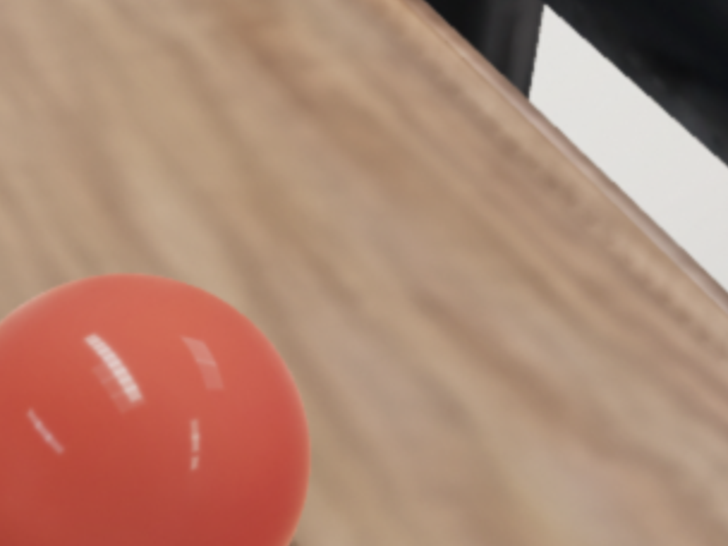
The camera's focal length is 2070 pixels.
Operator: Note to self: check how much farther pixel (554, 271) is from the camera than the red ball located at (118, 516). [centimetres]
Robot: 9.2
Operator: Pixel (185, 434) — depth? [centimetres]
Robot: 23.7
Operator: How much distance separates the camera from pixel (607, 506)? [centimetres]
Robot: 28.9
